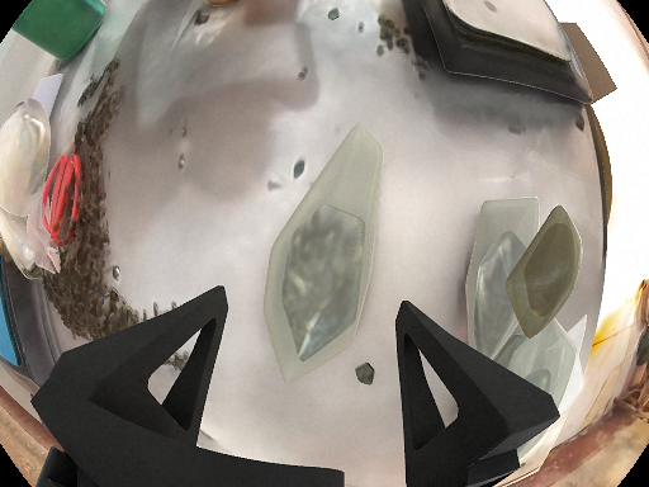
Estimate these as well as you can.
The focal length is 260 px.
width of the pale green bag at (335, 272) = 2.3 inches.
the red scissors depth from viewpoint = 6.1 inches.
